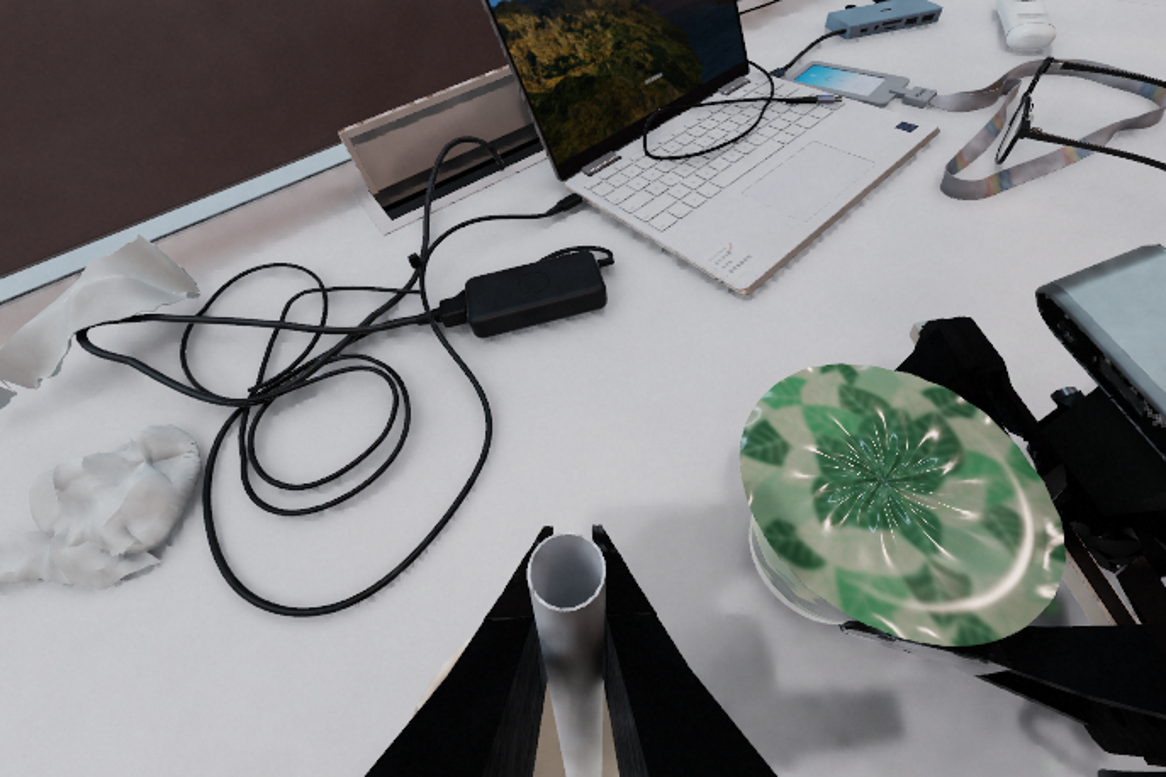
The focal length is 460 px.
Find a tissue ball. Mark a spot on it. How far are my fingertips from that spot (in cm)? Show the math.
Where the fingertips would meet: pixel (573, 550), depth ≈ 10.3 cm
Tissue ball: pixel (116, 519), depth ≈ 25.3 cm
Ahead = object depth − fingertip depth = 25.3 − 10.3 = 15.0 cm
Right of the fingertips ≈ -25.5 cm
Down from the fingertips ≈ 5.4 cm
Distance = √(ahead² + right² + down²) = √(15.0² + (-25.5)² + 5.4²) = 30.1 cm
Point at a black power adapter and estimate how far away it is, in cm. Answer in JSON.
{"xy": [538, 292], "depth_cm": 33.1}
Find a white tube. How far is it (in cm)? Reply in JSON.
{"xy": [572, 626], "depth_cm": 6.5}
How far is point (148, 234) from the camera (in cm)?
48.5
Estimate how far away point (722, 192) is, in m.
0.401
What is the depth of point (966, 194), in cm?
37.2
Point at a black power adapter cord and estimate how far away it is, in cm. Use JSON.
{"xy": [265, 606], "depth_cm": 23.3}
